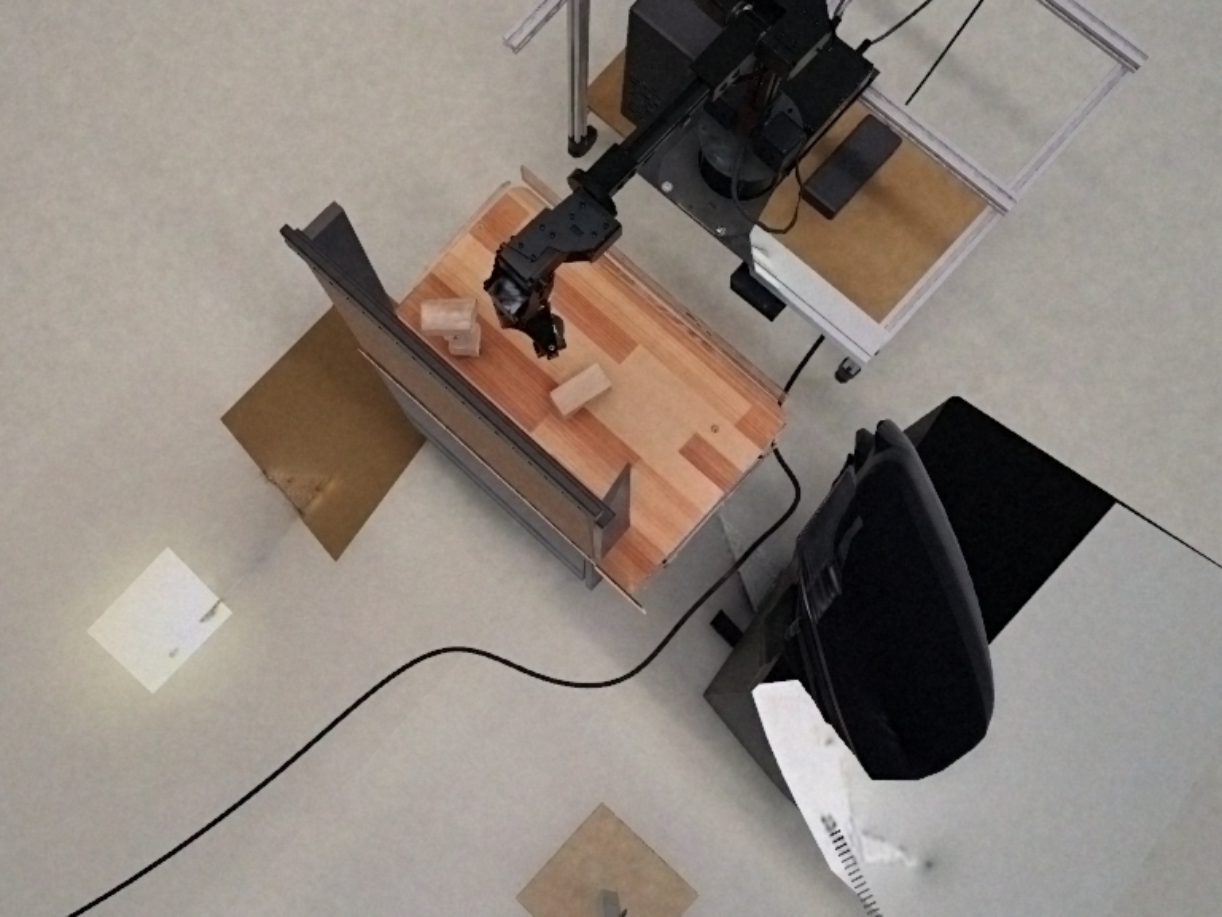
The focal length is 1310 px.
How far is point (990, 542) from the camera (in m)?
1.387
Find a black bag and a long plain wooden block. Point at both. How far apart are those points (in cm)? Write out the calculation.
Black bag: pixel (896, 615), depth ≈ 125.4 cm
Long plain wooden block: pixel (583, 394), depth ≈ 136.9 cm
Difference across the image ≈ 36.2 cm
Depth difference = 136.9 - 125.4 = 11.5 cm
Distance = sqrt(difference across the image^2 + depth difference^2) = sqrt(36.2^2 + 11.5^2) = 38.0 cm
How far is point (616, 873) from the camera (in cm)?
181.9
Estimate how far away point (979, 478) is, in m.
1.398
